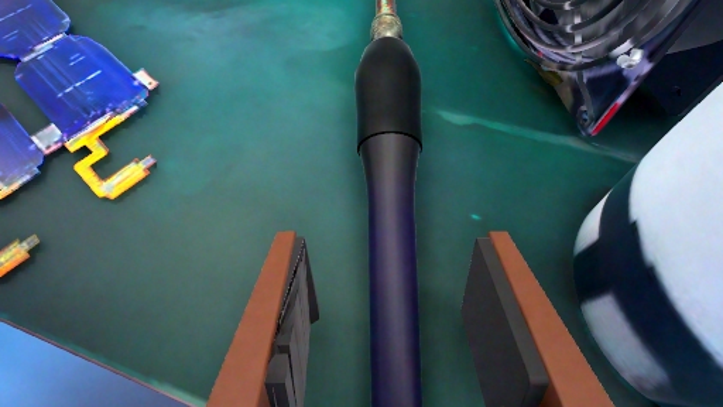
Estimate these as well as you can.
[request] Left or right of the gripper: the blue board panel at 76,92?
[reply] Left!
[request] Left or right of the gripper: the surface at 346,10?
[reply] Left!
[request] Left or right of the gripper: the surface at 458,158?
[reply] Right!
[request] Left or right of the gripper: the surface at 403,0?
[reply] Right!
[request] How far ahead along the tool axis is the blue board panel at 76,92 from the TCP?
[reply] Around 3.1 in forward.
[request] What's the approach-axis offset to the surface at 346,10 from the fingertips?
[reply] About 5.0 in.
